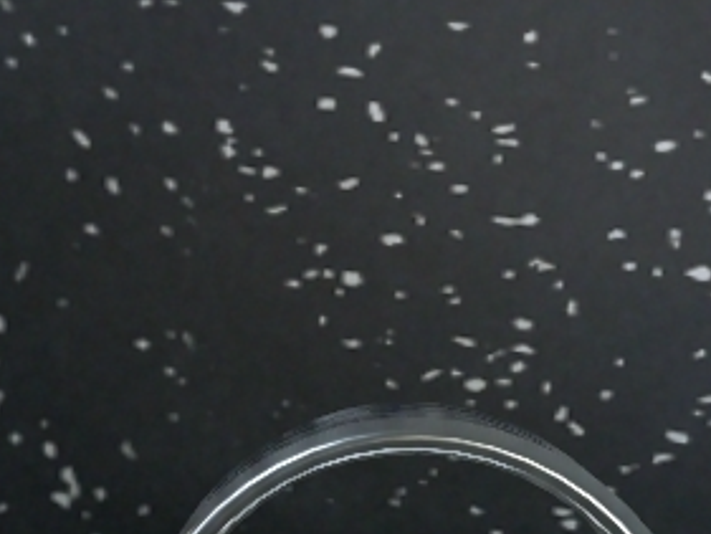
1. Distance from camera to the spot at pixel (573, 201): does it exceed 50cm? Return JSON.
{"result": false}
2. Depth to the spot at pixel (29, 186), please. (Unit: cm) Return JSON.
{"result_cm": 27.8}
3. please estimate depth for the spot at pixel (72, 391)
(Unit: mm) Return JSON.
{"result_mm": 289}
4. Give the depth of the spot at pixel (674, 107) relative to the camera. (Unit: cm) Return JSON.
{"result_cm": 26.4}
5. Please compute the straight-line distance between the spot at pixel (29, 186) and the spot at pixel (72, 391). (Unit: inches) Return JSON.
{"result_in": 2.1}
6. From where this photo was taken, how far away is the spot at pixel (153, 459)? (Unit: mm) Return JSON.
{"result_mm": 291}
